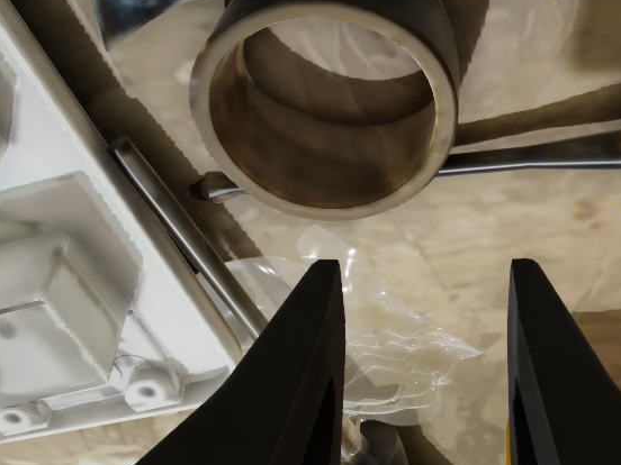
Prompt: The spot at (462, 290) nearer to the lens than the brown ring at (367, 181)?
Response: no

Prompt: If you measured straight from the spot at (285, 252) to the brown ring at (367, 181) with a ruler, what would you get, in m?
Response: 0.038 m

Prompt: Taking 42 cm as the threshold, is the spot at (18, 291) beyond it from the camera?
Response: no

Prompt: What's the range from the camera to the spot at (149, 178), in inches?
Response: 7.8 in

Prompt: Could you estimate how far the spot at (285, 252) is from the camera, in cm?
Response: 21.8 cm

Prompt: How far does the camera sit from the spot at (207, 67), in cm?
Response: 16.9 cm

